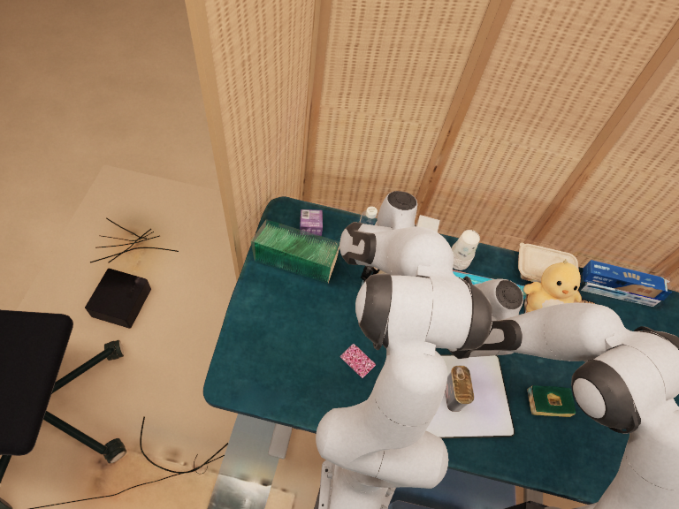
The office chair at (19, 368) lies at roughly 5.3 feet from the camera.
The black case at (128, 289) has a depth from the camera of 7.3 feet.
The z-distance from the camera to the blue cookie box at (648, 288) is 5.2 feet.
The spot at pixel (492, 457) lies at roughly 4.4 feet from the camera.
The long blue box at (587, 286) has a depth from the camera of 5.3 feet.
